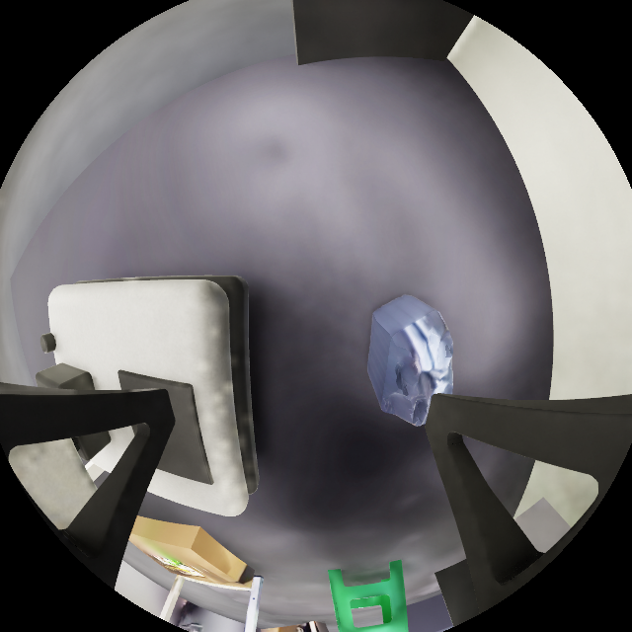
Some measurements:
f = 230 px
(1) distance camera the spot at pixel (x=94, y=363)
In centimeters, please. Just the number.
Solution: 27.5
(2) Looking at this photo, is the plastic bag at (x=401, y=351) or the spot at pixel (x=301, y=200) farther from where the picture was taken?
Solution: spot at pixel (x=301, y=200)
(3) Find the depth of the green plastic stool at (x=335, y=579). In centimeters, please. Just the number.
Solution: 59.2
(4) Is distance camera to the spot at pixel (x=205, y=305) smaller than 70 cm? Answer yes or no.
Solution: yes
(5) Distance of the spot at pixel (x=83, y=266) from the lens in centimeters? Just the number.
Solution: 44.9
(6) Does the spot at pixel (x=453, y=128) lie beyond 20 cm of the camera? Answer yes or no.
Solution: yes
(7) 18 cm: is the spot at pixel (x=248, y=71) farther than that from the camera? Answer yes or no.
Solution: yes
